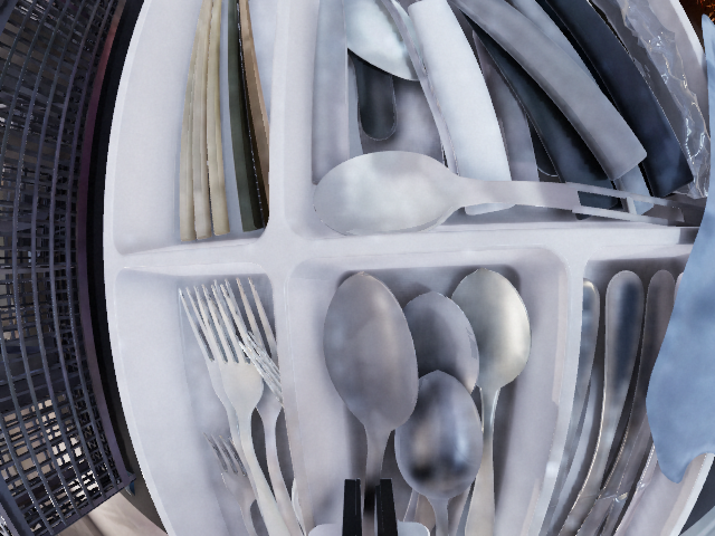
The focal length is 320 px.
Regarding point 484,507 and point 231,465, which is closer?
point 484,507

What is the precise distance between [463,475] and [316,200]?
0.120 meters

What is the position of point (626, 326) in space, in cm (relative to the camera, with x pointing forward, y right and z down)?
(10.4, 11.6, 2.5)

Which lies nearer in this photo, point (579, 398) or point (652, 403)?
point (652, 403)

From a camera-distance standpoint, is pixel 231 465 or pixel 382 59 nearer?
pixel 382 59

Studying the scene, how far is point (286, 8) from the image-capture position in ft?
0.315

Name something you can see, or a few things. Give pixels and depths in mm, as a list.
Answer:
- wooden chopstick [251,59]: 139 mm
- grey knife [615,137]: 79 mm
- spoon [365,325]: 114 mm
- dishwasher cutlery basket [46,373]: 127 mm

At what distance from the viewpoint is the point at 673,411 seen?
0.226 feet

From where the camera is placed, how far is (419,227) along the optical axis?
3.81 inches

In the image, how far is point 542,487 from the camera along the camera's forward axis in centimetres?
8.4

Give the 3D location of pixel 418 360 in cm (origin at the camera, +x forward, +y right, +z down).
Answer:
(13.0, 2.5, 3.9)

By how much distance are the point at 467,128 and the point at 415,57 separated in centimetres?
3.5

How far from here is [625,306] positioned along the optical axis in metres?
0.104

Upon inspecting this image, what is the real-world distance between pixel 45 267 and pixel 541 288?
269 millimetres

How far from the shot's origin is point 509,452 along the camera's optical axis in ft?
0.390

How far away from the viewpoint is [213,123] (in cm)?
14.3

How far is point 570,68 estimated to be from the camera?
0.082 m

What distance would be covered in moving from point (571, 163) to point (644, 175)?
38 millimetres
